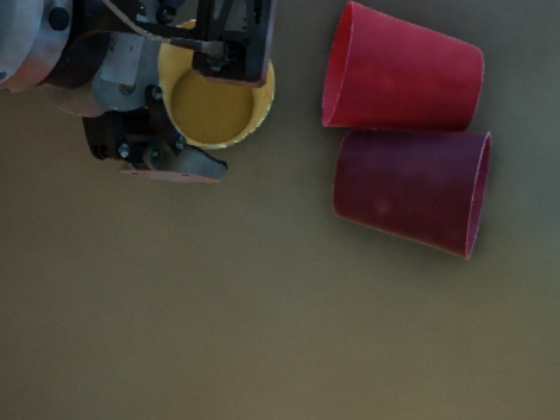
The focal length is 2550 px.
A straight line from the spot at (187, 306) to the pink red plastic cup at (416, 94) would be 0.19 m long.
The picture puts the pink red plastic cup at (416, 94) at a depth of 1.52 m.
The distance between the lens and the spot at (189, 127) is 1.58 m.
Along the camera's viewing axis, the purple plastic cup at (408, 183) is 1.51 m out.
